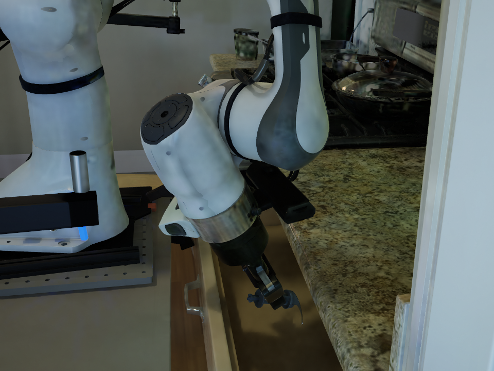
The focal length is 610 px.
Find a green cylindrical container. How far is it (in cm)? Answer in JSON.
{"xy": [241, 38], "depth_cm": 223.3}
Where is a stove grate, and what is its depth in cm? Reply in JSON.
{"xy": [342, 139], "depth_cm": 137.4}
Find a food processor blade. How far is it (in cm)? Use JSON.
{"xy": [290, 300], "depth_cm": 91.7}
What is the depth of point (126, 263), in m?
0.90
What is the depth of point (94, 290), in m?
0.86
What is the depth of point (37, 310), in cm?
80.4
